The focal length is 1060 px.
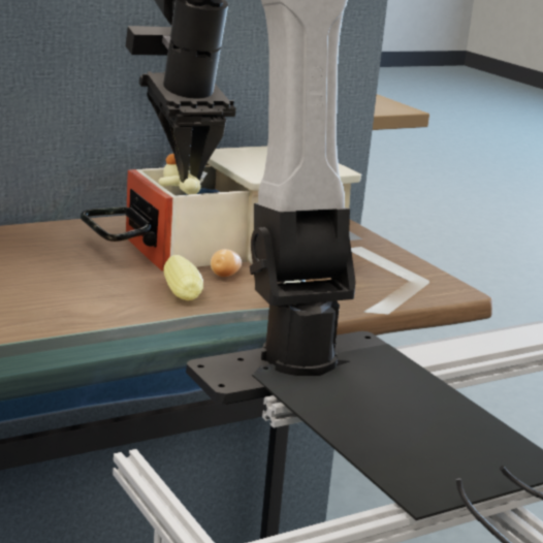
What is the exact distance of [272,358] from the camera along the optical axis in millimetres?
953

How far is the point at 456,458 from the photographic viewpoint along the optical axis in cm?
82.3

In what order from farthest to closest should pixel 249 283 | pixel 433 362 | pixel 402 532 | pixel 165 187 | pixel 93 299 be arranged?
pixel 165 187, pixel 249 283, pixel 93 299, pixel 433 362, pixel 402 532

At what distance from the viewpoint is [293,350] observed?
0.932 metres

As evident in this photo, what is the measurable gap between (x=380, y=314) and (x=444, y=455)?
33.2 centimetres

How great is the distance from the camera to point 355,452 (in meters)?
0.819

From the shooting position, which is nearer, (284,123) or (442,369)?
(284,123)

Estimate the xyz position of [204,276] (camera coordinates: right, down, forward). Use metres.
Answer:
(-0.075, 0.005, 1.205)

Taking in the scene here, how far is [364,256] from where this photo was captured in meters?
1.311

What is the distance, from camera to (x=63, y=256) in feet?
4.022

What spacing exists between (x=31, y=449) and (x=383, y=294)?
21.08 inches

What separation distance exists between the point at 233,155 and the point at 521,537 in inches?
26.04

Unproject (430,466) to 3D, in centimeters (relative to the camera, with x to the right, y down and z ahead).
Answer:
(12.2, 14.8, 80.9)

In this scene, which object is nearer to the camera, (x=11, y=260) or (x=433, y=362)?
(x=433, y=362)

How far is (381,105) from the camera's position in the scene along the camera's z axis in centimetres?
213.3

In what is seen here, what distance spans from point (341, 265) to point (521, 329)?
250 millimetres

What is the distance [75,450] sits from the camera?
56.88 inches
